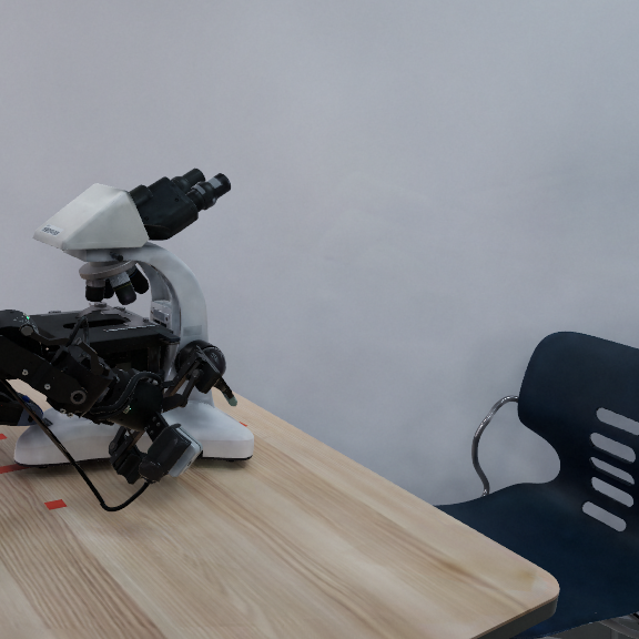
Estimate the camera's range to the chair at (572,366). [m] No need to be exact.
Answer:
The camera is 1.6 m from the chair at (572,366).
Is the point at (626,91) nearer than 3 m to the camera or not? Reply YES or NO.
Answer:
YES
Guess how far the point at (303,230) is from the lens. [m] No need to be exact.
Answer:
Close to 1.8 m.
